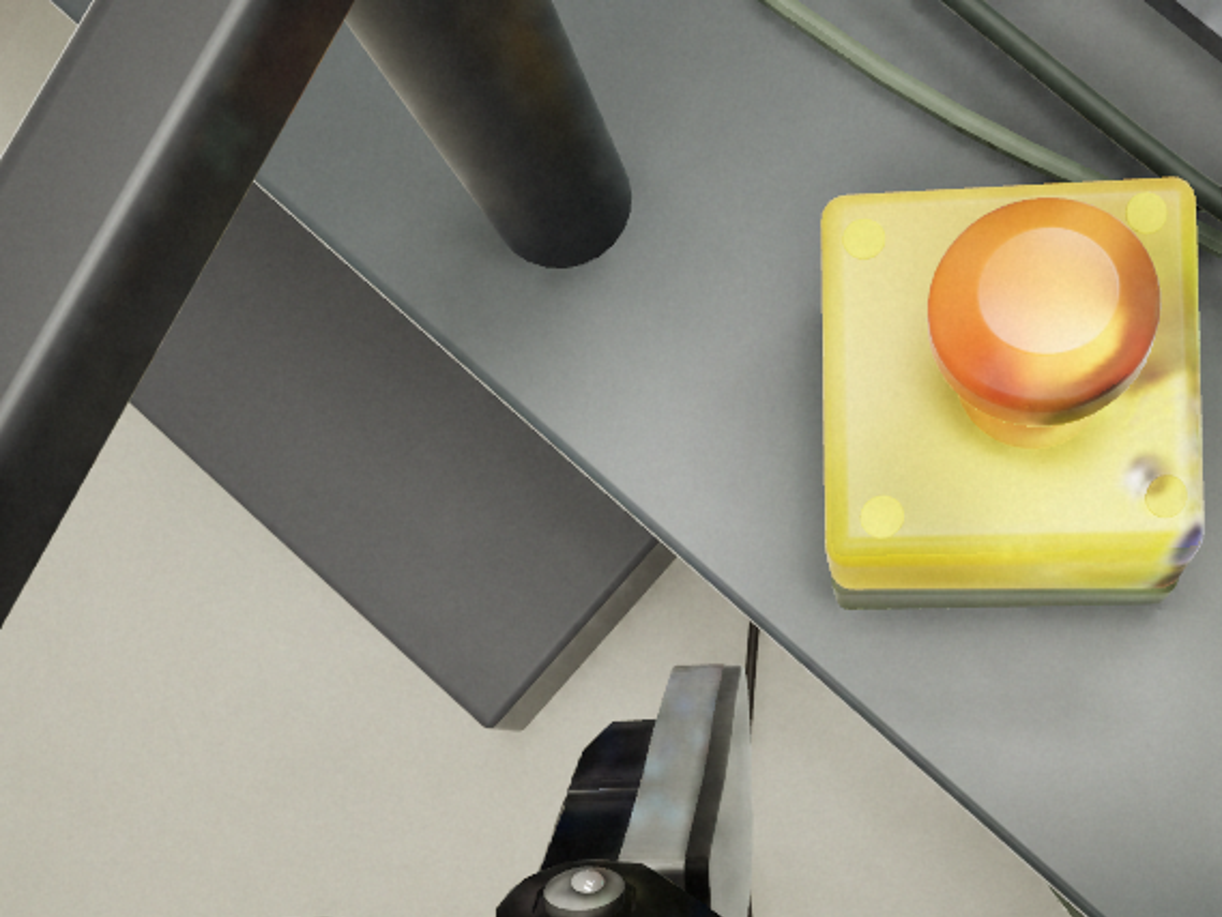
- Ignore everything else; how wide is the stop button?
a: 7 cm b: 4 cm
- a
